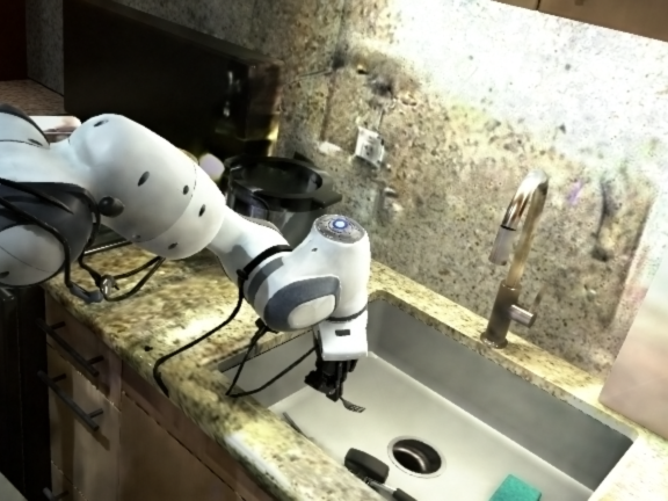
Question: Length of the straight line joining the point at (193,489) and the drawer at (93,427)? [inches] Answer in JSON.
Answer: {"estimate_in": 9.0}

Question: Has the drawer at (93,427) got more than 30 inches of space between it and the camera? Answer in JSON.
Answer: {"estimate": true}

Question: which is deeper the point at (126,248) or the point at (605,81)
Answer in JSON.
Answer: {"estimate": "point at (126,248)"}

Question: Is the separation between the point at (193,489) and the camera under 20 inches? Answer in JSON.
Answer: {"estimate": false}

